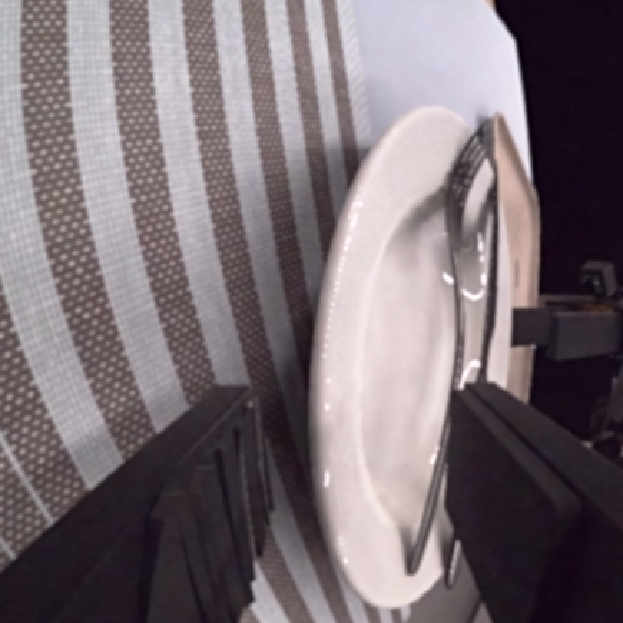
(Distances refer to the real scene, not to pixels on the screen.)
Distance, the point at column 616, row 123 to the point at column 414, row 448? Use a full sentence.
As the crow flies, the point at column 616, row 123 to the point at column 414, row 448 is 122.8 cm.

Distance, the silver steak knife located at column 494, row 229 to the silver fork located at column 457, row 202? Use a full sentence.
As the crow flies, the silver steak knife located at column 494, row 229 to the silver fork located at column 457, row 202 is 3.8 cm.

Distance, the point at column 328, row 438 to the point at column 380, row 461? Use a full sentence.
As the crow flies, the point at column 328, row 438 to the point at column 380, row 461 is 8.9 cm.

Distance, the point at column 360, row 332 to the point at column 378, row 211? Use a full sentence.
As the crow flies, the point at column 360, row 332 to the point at column 378, row 211 is 3.2 cm.

